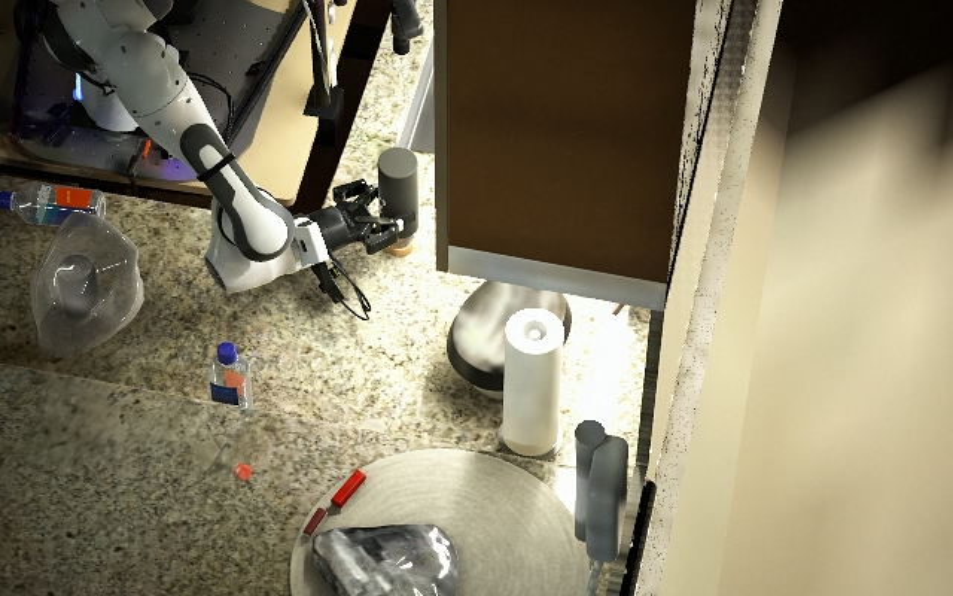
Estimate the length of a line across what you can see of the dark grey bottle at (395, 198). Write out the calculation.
Physical span: about 6.7 cm
Edge pixels: (378, 198), (418, 198)
Span in the image = 418 - 378 = 40 px
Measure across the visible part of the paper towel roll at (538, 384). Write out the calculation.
Physical span: about 9.1 cm
Edge pixels: (503, 384), (561, 385)
Span in the image = sqrt((561 - 503)^2 + (385 - 384)^2) = 58 px
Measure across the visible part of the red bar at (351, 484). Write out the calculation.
Physical span: about 7.1 cm
Edge pixels: (333, 506), (362, 472)
Span in the image = sqrt((362 - 333)^2 + (506 - 472)^2) = 45 px
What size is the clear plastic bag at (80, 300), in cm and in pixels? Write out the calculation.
Physical span: about 24.8 cm
Edge pixels: (50, 355), (120, 231)
Span in the image = sqrt((120 - 50)^2 + (355 - 231)^2) = 142 px
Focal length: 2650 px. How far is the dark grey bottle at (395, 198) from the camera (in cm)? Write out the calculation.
Depth = focal length * physical span / span in the image = 2650 * 6.7 / 40 = 443.9 cm
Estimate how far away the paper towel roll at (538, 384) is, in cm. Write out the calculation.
Depth = focal length * physical span / span in the image = 2650 * 9.1 / 58 = 415.8 cm
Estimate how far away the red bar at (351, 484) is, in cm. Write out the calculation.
Depth = focal length * physical span / span in the image = 2650 * 7.1 / 45 = 418.1 cm
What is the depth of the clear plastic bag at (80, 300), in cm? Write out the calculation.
Depth = focal length * physical span / span in the image = 2650 * 24.8 / 142 = 462.8 cm
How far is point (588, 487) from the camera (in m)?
3.49
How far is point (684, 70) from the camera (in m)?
3.34
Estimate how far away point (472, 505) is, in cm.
408.8
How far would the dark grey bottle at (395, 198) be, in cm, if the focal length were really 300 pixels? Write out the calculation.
Depth = focal length * physical span / span in the image = 300 * 6.7 / 40 = 50.2 cm
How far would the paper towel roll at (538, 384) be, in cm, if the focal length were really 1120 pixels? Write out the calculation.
Depth = focal length * physical span / span in the image = 1120 * 9.1 / 58 = 175.7 cm
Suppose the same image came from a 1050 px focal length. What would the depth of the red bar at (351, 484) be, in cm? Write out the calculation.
Depth = focal length * physical span / span in the image = 1050 * 7.1 / 45 = 165.7 cm
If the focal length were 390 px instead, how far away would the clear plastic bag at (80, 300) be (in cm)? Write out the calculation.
Depth = focal length * physical span / span in the image = 390 * 24.8 / 142 = 68.1 cm
